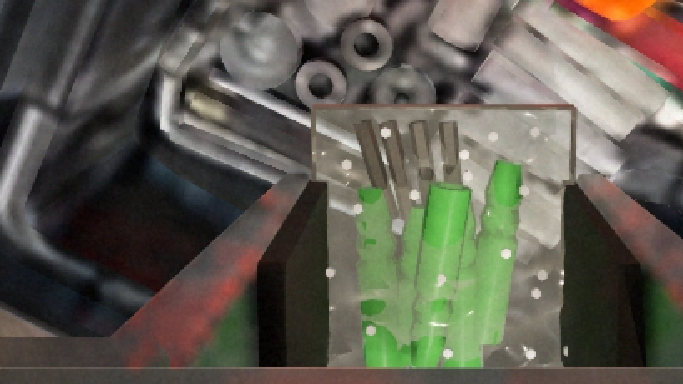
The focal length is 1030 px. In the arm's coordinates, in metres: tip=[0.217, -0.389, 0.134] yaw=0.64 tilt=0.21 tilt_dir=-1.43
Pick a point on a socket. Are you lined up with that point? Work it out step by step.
Socket: pixel (483, 0)
Going straight down, the gripper lands at: (459, 186)
Error right in the image ~ 0.004 m
Error up in the image ~ 0.036 m
Image right, in the arm's axes = (cos(yaw), sin(yaw)) = (cos(0.64), sin(0.64)) = (0.802, 0.597)
Image up, in the arm's axes = (-sin(yaw), cos(yaw)) = (-0.597, 0.802)
Move = error right * image right + error up * image up = 0.004 * (0.802, 0.597) + 0.036 * (-0.597, 0.802) = (-0.018, 0.031) m
Goal = tip + move = (0.217, -0.389) + (-0.018, 0.031) = (0.199, -0.358) m
Length of the move = sqrt((-0.018)**2 + 0.031**2) = 0.036 m
Lined up (within 0.02 m)? 0.036 >= 0.02, so no
